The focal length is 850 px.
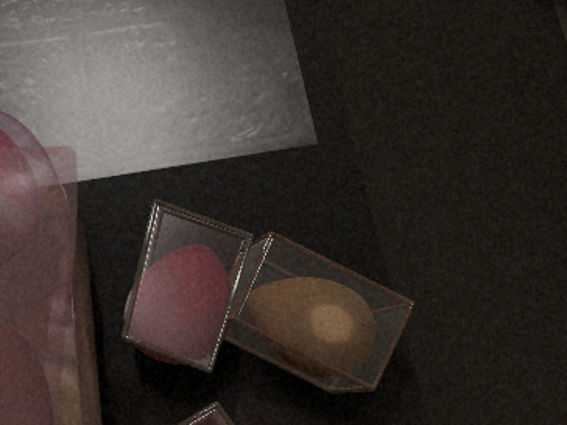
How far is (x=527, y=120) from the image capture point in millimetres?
1279

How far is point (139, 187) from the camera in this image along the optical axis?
1.357ft

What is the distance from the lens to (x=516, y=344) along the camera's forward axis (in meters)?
1.167

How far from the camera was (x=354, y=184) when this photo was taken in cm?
42.4

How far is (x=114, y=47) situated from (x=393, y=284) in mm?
803

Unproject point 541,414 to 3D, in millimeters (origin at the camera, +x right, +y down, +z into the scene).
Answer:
(345, 271, 1140)

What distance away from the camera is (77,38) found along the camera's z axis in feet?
1.429

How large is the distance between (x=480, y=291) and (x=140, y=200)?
856mm

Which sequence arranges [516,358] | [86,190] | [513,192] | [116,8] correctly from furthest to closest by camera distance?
[513,192] > [516,358] > [116,8] > [86,190]

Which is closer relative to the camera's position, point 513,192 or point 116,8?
point 116,8

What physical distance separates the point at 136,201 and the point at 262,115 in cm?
7.7

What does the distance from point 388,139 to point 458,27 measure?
227mm

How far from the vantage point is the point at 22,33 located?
43.4cm

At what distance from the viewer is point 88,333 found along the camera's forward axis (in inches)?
14.28

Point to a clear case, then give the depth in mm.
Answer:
(178,326), 347 mm

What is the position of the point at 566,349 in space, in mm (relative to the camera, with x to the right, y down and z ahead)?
(389, 189, 1171)

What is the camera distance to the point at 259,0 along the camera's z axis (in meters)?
0.452

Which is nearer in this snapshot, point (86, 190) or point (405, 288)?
point (86, 190)
